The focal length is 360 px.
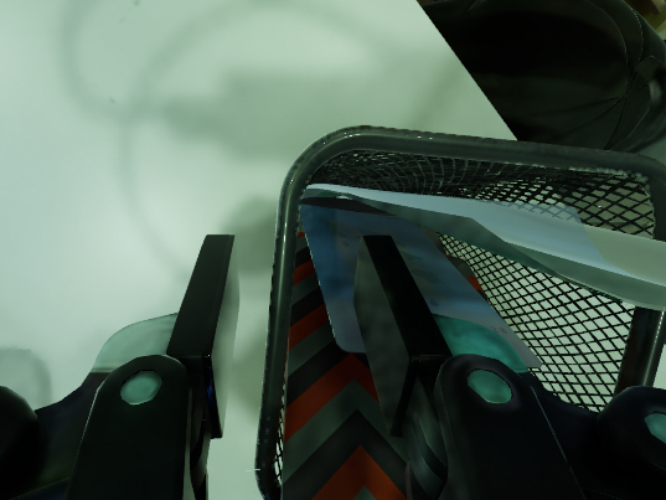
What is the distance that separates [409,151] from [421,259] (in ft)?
0.208

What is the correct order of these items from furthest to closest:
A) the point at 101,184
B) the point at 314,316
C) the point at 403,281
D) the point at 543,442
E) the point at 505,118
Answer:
the point at 505,118, the point at 101,184, the point at 314,316, the point at 403,281, the point at 543,442

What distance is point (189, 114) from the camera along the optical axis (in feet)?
0.541

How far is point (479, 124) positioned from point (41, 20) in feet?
0.721

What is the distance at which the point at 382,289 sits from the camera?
70mm

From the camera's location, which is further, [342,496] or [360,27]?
[360,27]

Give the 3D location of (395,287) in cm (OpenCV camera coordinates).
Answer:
(1.1, 0.7, 7.0)

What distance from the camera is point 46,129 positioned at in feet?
0.491

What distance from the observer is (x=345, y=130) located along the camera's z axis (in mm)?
75

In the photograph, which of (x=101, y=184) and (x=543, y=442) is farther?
(x=101, y=184)

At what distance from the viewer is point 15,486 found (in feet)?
0.121

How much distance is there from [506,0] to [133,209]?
713 millimetres

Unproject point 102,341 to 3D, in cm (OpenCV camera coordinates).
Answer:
(-12.1, 4.8, 17.3)

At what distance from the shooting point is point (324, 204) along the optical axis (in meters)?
0.187

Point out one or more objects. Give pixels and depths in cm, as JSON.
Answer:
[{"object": "translucent plastic packet", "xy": [538, 241], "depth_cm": 4.6}, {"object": "mesh basket", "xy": [469, 158], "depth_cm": 8.4}]

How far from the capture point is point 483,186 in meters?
0.137

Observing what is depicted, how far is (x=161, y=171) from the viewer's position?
0.166 metres

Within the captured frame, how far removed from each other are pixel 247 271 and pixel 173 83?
10.0cm
